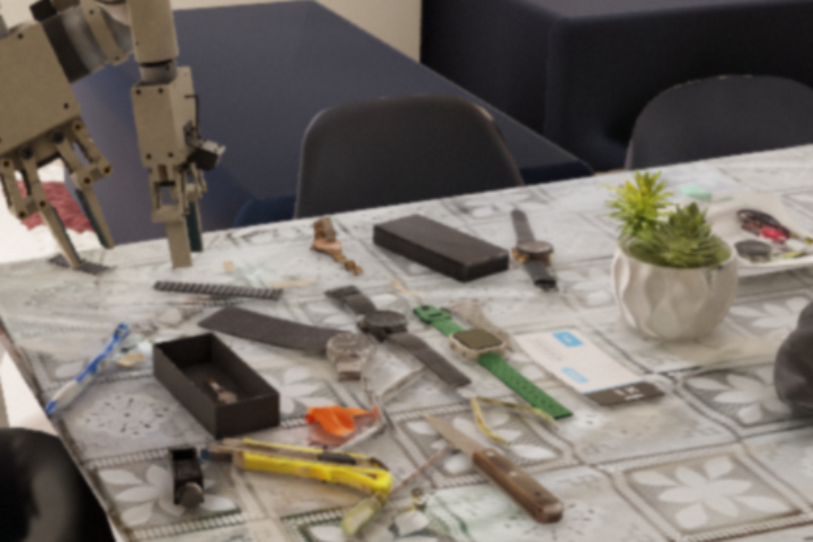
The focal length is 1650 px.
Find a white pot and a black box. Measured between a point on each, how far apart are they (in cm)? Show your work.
White pot: pixel (663, 274), depth ≈ 156.1 cm
Black box: pixel (252, 397), depth ≈ 147.6 cm
Difference in the image plane ≈ 40.2 cm
Depth difference = 156.1 - 147.6 = 8.5 cm
Straight-line distance = √(difference in the image plane² + depth difference²) = √(40.2² + 8.5²) = 41.1 cm
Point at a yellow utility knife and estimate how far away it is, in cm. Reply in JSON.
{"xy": [256, 458], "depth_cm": 135.4}
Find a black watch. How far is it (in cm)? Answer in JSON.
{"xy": [395, 331], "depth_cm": 160.6}
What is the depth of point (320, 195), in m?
2.136
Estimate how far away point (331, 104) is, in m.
3.493
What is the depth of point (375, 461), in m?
1.338
